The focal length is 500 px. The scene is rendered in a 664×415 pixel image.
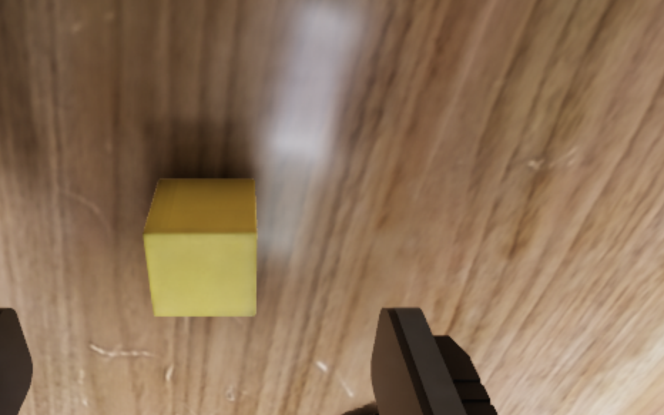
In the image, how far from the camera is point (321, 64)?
0.121 meters

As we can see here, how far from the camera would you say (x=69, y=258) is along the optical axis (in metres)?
0.138

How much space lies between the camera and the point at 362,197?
143mm

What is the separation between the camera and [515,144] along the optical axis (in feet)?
0.463

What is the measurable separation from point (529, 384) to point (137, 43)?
17.5 cm

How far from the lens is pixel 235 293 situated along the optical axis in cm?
12.0

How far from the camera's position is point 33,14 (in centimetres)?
10.4

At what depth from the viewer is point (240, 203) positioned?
122 mm

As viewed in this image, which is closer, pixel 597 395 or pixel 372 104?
pixel 372 104

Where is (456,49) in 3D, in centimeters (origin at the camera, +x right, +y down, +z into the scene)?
(2.8, -3.7, 12.5)

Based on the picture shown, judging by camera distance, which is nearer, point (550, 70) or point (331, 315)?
point (550, 70)

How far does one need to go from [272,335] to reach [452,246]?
6.4 centimetres

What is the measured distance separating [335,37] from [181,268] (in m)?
0.064

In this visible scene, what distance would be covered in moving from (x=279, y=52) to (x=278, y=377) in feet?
0.373

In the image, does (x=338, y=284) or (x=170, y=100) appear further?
(x=338, y=284)

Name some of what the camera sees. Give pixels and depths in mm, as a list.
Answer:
- yellow block (214, 226): 112 mm

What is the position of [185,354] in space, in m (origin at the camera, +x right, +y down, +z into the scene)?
(-0.050, 0.050, 0.166)

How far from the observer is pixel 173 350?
0.164 meters
